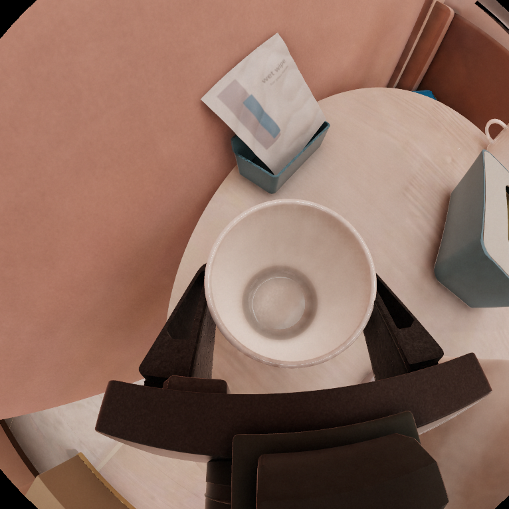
[request] How much more must the gripper move forward for its fingers to be level with the blue grey tissue box at (456,258)?
A. 2.0 centimeters
B. 8.1 centimeters
C. 1.0 centimeters
D. 4.0 centimeters
[reply] D
[request] How much more must the gripper move forward for its fingers to be level with the white packet at (276,90)?
A. 3.8 centimeters
B. 2.0 centimeters
C. 13.4 centimeters
D. 7.1 centimeters
[reply] C
[request] lateral offset of the blue grey tissue box at (456,258) from the gripper fingers?
A. right: 17.8 centimeters
B. left: 17.8 centimeters
[reply] A
